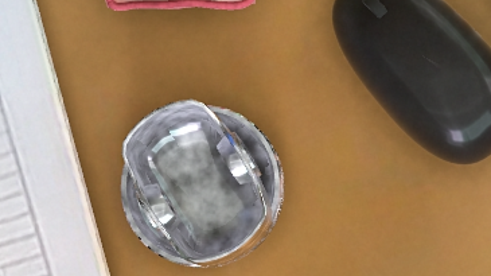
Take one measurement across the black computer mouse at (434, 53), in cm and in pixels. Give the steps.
Actual span ≈ 5.9 cm
Endpoints: (382, 107), (467, 21)
Span in the image = √((467 - 382)² + (107 - 21)²) = 121 px
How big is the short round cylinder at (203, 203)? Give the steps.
Actual span ≈ 7.8 cm
Endpoints: (203, 103), (203, 267)
Span in the image = 267 - 103 = 164 px
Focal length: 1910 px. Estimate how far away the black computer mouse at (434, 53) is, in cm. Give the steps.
Distance = focal length × actual span / span in the image = 1910 × 5.9 / 121 = 93.1 cm
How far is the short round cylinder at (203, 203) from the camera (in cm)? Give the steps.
Distance = focal length × actual span / span in the image = 1910 × 7.8 / 164 = 90.8 cm
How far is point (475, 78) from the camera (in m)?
0.915
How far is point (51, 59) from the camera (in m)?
0.963
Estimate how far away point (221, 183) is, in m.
0.940
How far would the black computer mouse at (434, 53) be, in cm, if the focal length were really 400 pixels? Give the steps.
Distance = focal length × actual span / span in the image = 400 × 5.9 / 121 = 19.5 cm
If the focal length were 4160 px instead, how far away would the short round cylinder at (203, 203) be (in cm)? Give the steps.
Distance = focal length × actual span / span in the image = 4160 × 7.8 / 164 = 197.9 cm
